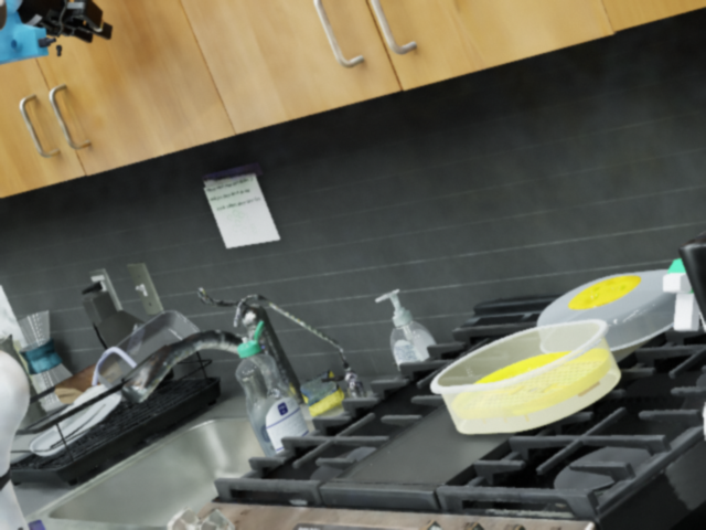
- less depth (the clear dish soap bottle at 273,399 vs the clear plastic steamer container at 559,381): the clear plastic steamer container
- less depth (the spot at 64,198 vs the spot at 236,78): the spot at 236,78
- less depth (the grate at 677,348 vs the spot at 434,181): the grate at 677,348
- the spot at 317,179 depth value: 289 centimeters
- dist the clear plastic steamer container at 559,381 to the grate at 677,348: 18 centimeters
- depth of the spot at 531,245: 256 centimeters
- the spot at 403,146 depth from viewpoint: 268 centimeters
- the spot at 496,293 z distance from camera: 266 centimeters
